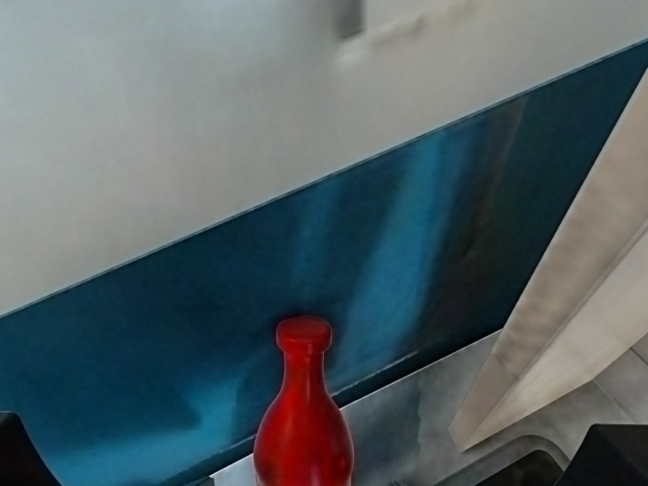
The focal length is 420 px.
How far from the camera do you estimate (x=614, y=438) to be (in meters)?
0.049

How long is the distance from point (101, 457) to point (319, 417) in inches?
3.28

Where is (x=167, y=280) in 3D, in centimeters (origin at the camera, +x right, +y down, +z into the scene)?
(-3.8, 0.9, 9.7)

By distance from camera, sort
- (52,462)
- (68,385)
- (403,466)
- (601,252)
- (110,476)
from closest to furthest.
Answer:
(601,252) < (68,385) < (52,462) < (110,476) < (403,466)

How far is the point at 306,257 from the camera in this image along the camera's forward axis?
0.117m

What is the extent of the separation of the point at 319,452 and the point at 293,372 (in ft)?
0.084

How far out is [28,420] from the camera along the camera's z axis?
11.0 cm

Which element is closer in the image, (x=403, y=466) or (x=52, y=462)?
(x=52, y=462)

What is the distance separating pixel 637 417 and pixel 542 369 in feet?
0.364

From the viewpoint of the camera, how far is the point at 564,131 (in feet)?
0.434

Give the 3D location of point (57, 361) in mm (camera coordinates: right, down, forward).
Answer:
(-66, 29, 99)

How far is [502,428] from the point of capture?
0.189m

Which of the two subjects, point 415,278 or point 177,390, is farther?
point 415,278

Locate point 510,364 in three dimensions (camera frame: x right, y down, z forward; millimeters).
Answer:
(50, 33, 115)

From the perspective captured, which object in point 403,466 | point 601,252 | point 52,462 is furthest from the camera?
point 403,466

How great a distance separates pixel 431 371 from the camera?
21.1 cm

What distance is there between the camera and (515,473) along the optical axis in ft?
0.585

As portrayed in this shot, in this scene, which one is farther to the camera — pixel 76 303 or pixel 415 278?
pixel 415 278

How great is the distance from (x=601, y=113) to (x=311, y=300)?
10.7 centimetres

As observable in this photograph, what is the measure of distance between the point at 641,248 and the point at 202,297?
9.2 centimetres

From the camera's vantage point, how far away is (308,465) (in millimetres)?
128

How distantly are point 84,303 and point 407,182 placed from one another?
0.278 ft

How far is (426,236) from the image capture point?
139 mm
